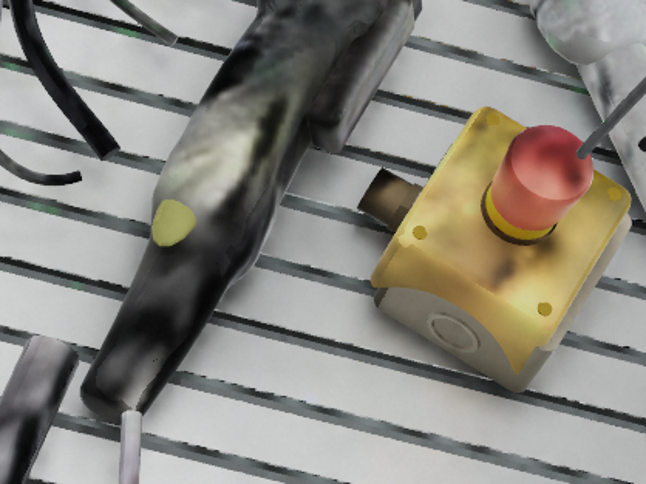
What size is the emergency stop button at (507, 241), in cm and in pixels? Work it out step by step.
Physical size ≈ 8.5 cm
Edge pixels: (414, 183), (590, 292)
Apparent size = sqrt((590 - 414)^2 + (292 - 183)^2) = 207 px
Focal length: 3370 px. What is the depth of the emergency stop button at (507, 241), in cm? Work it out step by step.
Distance = focal length * physical size / apparent size = 3370 * 8.5 / 207 = 138.4 cm
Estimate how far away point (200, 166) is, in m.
1.32
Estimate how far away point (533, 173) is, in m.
1.29
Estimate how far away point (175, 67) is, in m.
1.39
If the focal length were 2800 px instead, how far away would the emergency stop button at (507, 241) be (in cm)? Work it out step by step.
Distance = focal length * physical size / apparent size = 2800 * 8.5 / 207 = 115.0 cm
